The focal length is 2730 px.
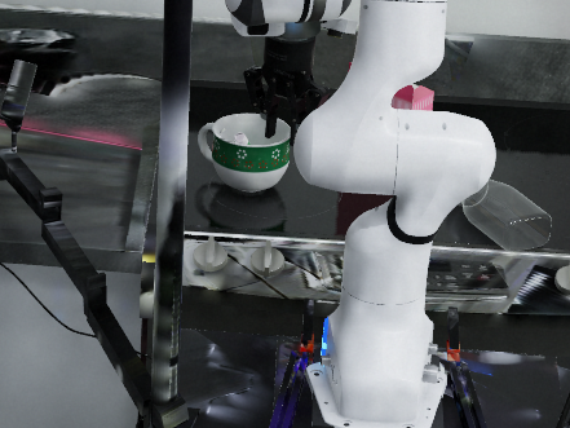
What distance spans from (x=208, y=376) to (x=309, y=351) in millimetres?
149

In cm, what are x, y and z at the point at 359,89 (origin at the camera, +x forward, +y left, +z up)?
(343.2, -9.4, 15.6)

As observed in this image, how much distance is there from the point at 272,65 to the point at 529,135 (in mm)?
568

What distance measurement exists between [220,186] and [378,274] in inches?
27.31

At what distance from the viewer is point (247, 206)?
13.437ft

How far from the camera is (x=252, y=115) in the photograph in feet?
13.70

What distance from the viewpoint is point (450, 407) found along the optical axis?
3641 millimetres

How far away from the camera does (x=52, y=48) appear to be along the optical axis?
177.62 inches

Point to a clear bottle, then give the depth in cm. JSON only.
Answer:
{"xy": [500, 220], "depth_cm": 399.1}

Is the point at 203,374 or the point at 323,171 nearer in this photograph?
the point at 323,171

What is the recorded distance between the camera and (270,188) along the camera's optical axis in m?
4.16

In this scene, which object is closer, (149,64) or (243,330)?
(243,330)

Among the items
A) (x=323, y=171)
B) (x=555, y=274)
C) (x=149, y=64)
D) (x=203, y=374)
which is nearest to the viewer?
(x=323, y=171)

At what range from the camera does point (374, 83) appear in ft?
11.23

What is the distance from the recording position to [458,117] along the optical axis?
3466 millimetres

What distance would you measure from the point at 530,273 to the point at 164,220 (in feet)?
2.55

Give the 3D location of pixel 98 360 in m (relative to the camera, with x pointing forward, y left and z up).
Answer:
(4.066, 0.277, -0.217)

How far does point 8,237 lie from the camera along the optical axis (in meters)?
3.97
